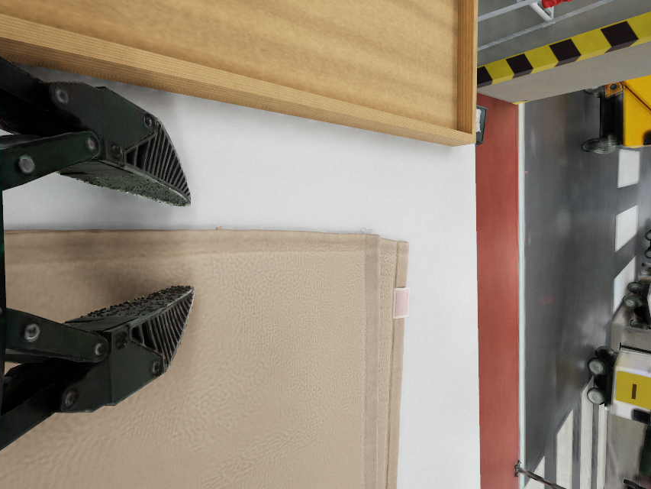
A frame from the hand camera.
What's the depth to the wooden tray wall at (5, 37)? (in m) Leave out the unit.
0.133

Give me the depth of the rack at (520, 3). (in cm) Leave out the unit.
134.2

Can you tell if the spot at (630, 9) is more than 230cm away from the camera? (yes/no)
No.

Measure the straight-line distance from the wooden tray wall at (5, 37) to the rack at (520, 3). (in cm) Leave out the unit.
169.8

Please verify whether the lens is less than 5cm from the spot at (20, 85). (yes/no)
No.

